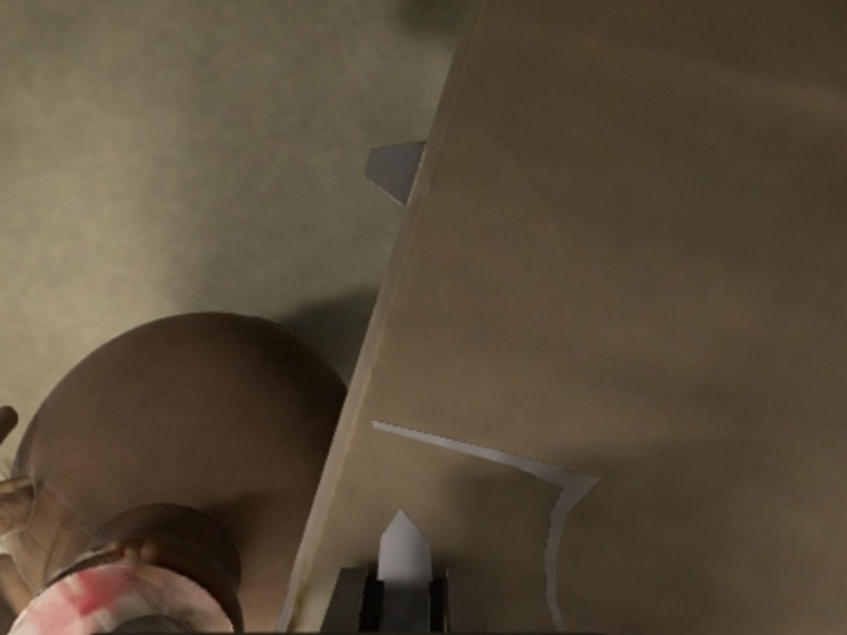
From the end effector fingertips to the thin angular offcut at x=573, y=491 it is 3.3 centimeters.
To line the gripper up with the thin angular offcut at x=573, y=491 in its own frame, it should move 2.7 centimeters to the right and 1.7 centimeters up.
